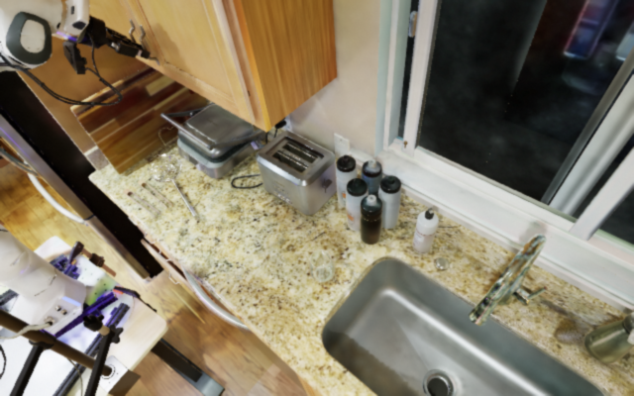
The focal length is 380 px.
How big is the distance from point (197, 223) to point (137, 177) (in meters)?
0.412

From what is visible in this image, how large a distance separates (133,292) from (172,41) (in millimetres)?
808

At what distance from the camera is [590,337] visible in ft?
3.362

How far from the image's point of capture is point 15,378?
1144mm

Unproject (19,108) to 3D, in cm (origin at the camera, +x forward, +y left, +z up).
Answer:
(136.6, 107.9, 32.5)

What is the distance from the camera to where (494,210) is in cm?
111.2

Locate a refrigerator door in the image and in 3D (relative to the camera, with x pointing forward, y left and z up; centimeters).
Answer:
(30,155), at (147.1, 112.0, 16.4)

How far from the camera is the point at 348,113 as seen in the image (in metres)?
1.228

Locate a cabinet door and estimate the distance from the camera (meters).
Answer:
(194,40), 0.927 meters

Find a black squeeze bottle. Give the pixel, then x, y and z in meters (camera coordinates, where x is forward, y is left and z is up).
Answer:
(372,208), at (1.155, -0.172, -0.032)

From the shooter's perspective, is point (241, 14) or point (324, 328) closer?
point (241, 14)

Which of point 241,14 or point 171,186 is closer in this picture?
point 241,14

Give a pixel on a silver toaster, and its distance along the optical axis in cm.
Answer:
(292,156), 134.9 cm

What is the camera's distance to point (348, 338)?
1351 mm

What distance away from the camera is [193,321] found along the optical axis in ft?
7.001

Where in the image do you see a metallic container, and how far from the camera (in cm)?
(599, 341), 98.8 cm

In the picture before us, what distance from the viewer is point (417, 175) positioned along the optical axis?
1.222 metres

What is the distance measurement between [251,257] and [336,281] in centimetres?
31.4

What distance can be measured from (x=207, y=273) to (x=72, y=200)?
856 millimetres

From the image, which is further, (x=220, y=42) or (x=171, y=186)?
(x=171, y=186)

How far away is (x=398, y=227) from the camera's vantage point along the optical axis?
1345 mm

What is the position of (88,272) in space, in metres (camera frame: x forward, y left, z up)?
(1.356, 0.822, -0.269)
